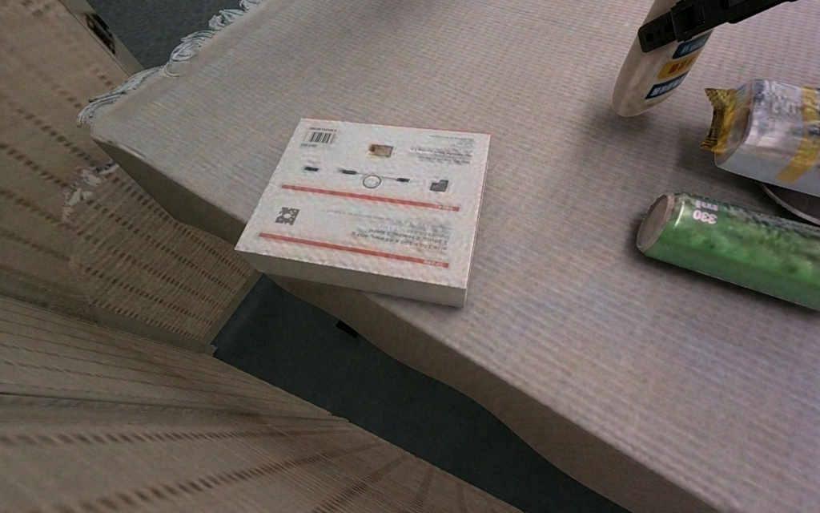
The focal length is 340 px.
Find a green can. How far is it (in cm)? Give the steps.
Location: (715, 244)
Endpoints: (725, 281), (748, 209)
Size in the image = √((748 − 725)² + (281 − 209)²) = 76 px
True size ≈ 5.6 cm
Depth = focal length × true size / size in the image = 340 × 5.6 / 76 = 25.1 cm
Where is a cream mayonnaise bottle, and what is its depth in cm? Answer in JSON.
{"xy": [669, 67], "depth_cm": 30.2}
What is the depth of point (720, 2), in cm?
21.6
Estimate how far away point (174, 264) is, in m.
0.82
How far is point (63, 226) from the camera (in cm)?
59.9
